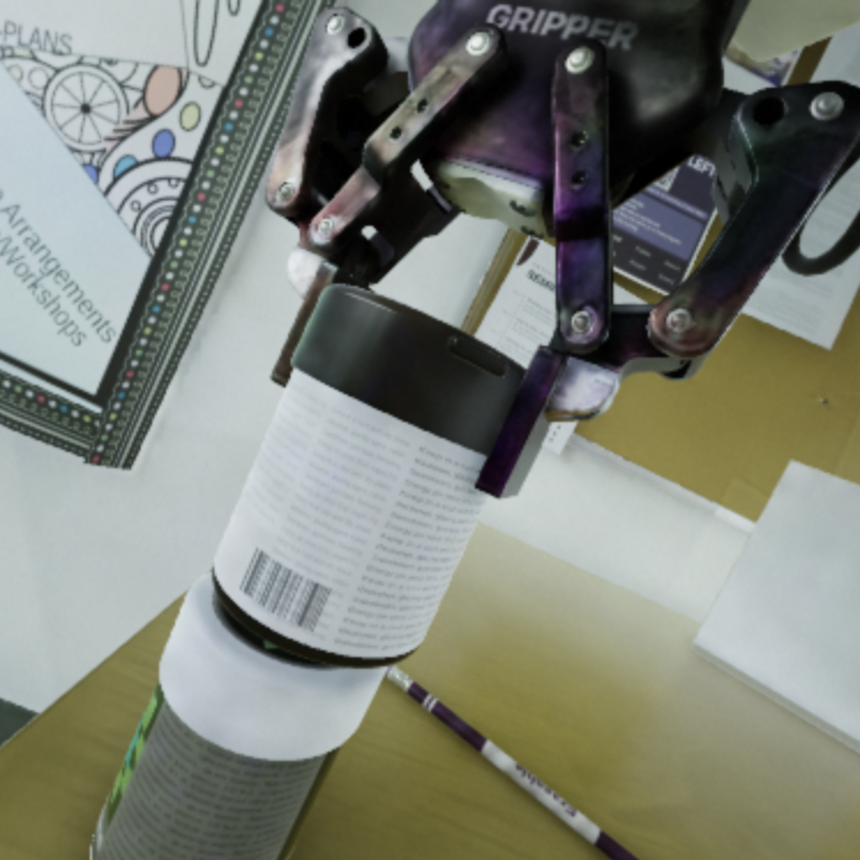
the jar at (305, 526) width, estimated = 56mm
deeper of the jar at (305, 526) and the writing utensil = the writing utensil
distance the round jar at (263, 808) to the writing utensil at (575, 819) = 169mm
